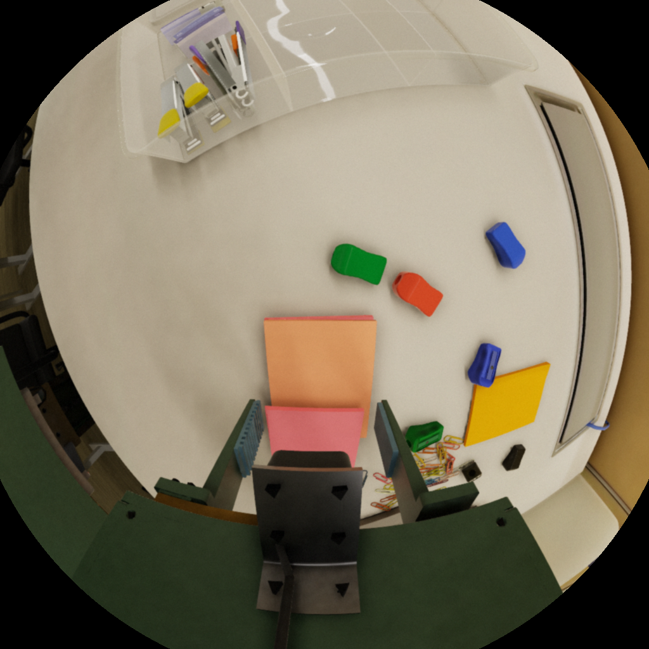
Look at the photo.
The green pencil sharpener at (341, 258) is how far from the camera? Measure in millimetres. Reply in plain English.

The z-distance from the camera to the green pencil sharpener at (341, 258) is 146 mm.

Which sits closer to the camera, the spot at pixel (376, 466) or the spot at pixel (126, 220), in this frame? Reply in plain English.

Of the spot at pixel (376, 466) and the spot at pixel (126, 220), the camera is closer to the spot at pixel (126, 220).

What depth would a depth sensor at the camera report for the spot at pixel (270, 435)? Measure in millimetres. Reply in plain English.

The depth at the spot at pixel (270, 435) is 184 mm.

